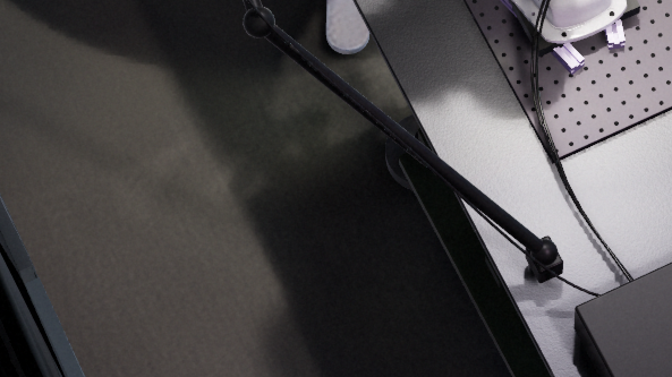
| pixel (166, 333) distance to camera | 5.45 metres. |
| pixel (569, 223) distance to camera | 4.66 metres. |
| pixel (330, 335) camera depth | 5.44 metres. |
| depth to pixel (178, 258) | 5.51 metres. |
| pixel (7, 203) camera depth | 5.57 metres. |
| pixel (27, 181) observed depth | 5.58 metres. |
